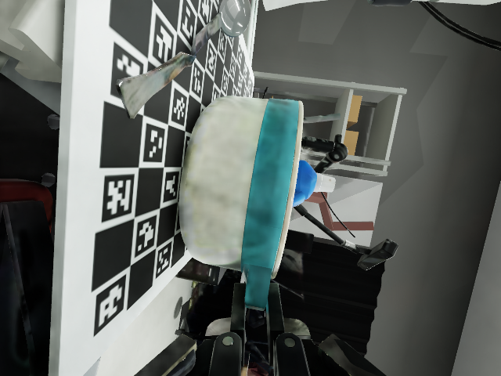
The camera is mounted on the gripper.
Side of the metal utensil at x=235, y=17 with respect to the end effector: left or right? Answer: left
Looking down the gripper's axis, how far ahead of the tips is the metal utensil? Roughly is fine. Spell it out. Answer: six centimetres
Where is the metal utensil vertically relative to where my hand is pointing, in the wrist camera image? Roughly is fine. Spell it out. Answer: up by eighteen centimetres
